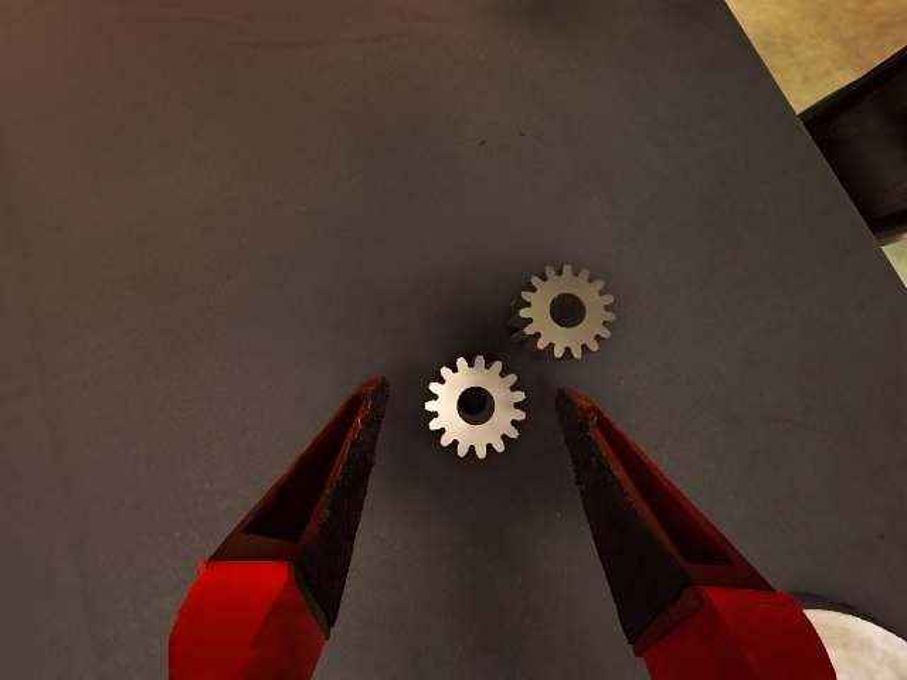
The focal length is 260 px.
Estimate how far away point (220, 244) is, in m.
0.145
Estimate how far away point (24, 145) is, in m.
0.153
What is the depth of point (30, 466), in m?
0.131
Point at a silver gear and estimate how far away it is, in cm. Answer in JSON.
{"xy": [539, 330], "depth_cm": 11.3}
